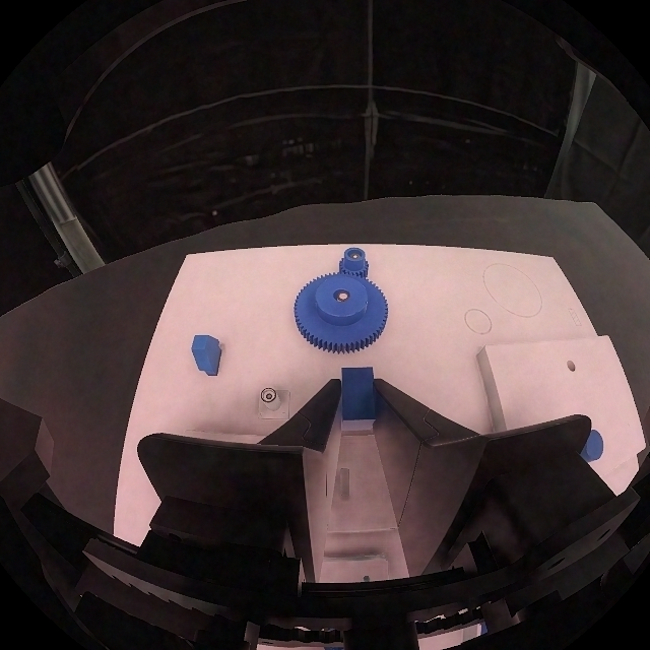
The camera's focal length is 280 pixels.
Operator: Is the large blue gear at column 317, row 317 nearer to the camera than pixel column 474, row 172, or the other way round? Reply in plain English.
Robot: From the camera's viewpoint, the closer of pixel column 474, row 172 and the large blue gear at column 317, row 317 is the large blue gear at column 317, row 317.
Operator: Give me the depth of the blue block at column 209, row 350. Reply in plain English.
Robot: The distance from the camera to the blue block at column 209, row 350 is 15.2 cm.
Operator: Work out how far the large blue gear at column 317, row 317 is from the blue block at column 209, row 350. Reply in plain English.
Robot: The estimated distance from the blue block at column 209, row 350 to the large blue gear at column 317, row 317 is 7.0 cm.
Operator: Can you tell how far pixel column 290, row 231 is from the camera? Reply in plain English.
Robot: Pixel column 290, row 231 is at a depth of 24.9 cm.
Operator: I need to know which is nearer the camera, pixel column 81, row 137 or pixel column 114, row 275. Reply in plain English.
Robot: Checking pixel column 81, row 137 against pixel column 114, row 275, the one with less depth is pixel column 114, row 275.
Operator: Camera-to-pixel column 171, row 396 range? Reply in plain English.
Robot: Pixel column 171, row 396 appears at a camera distance of 15.5 cm.
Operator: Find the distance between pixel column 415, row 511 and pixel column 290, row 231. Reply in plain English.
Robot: The segment joining pixel column 415, row 511 and pixel column 290, row 231 has a length of 24.2 cm.
